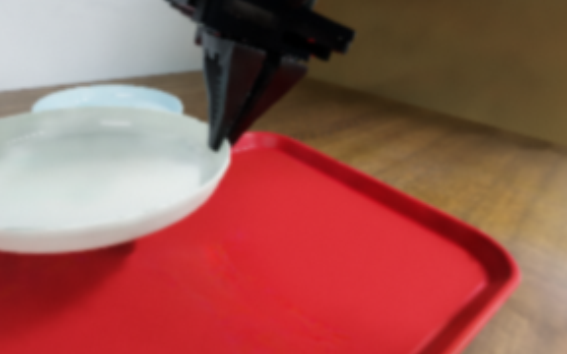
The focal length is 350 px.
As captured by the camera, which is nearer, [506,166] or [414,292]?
[414,292]

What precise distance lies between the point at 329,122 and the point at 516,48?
321 mm

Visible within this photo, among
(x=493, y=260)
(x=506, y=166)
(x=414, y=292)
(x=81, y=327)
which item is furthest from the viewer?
(x=506, y=166)

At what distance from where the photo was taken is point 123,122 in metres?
0.281

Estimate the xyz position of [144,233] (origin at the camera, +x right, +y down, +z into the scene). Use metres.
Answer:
(-0.069, 0.028, 0.156)

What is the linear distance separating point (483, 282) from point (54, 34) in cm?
66.4

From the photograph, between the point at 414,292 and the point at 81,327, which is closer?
the point at 81,327

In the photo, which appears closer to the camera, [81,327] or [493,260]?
[81,327]

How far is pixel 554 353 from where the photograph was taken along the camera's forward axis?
0.789ft

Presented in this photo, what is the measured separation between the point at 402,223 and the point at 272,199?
4.70 inches

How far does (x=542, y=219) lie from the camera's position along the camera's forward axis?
401mm

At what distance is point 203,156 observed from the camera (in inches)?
9.95

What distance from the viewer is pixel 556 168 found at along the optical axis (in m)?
0.546

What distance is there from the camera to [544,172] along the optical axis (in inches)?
20.68

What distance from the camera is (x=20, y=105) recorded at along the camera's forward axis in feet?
1.482

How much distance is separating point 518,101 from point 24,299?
74.4 centimetres

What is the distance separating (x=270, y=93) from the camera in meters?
0.219

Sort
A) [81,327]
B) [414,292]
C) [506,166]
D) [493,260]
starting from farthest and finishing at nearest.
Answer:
[506,166] > [493,260] > [414,292] > [81,327]

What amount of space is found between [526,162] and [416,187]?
0.742 feet

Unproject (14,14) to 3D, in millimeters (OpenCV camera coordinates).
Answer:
(-417, -249, 474)

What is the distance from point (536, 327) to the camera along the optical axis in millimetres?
257

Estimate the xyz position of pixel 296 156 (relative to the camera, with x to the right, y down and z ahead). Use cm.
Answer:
(0.7, -2.3, 42.8)

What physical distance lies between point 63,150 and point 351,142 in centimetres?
38.0
